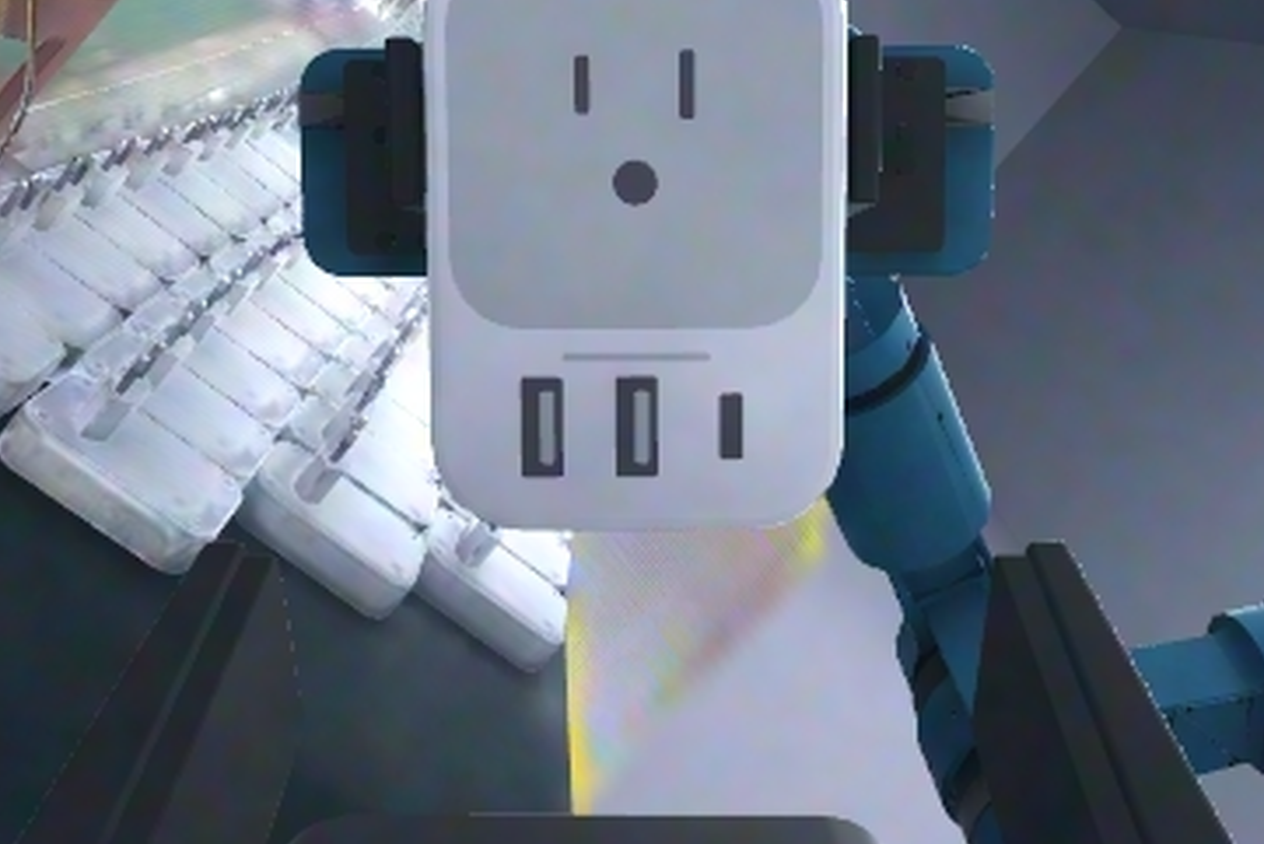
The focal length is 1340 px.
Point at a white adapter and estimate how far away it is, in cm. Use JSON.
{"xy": [719, 148], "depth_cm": 18.7}
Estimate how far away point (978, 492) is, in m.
0.576
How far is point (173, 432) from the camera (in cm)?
55.1
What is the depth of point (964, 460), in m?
0.565
